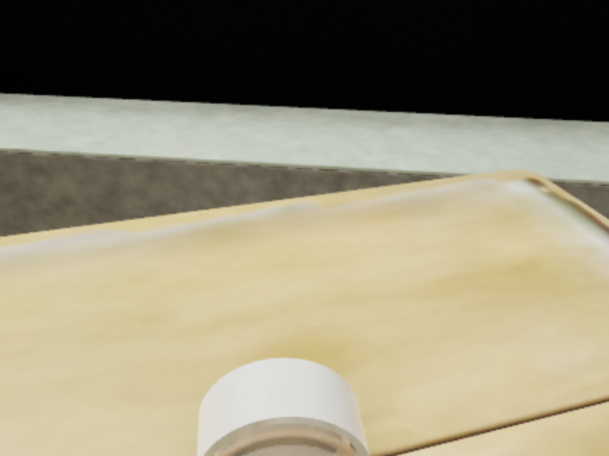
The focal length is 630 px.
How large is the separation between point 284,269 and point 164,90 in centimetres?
33.2

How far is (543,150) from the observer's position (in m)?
0.447

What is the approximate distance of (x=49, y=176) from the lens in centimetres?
43.1

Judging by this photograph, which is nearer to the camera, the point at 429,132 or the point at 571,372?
the point at 571,372

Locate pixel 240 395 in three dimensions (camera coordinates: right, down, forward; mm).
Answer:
(-13, 35, 131)

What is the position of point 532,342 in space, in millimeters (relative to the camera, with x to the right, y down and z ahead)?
(78, 39, 220)

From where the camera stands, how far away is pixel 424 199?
1.014 feet

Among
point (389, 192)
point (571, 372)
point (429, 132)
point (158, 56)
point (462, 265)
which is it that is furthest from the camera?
point (158, 56)

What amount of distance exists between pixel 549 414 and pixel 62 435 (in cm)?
14.3

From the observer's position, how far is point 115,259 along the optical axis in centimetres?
25.3

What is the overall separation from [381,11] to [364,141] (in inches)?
4.57

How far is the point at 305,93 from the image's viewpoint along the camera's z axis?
20.84 inches

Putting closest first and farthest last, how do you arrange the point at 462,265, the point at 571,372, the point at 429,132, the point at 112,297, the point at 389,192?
the point at 571,372 → the point at 112,297 → the point at 462,265 → the point at 389,192 → the point at 429,132

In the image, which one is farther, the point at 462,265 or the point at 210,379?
the point at 462,265

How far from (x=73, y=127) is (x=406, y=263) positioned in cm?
29.9

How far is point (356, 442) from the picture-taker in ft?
0.425

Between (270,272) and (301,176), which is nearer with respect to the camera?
(270,272)

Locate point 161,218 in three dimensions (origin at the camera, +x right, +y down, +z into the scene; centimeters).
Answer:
(-6.4, -0.4, 28.3)

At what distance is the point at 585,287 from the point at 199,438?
6.91 inches

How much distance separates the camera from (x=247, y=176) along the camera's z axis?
16.64 inches

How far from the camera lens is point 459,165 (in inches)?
16.54

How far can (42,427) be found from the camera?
0.582 feet

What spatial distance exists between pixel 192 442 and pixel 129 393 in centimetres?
2.8
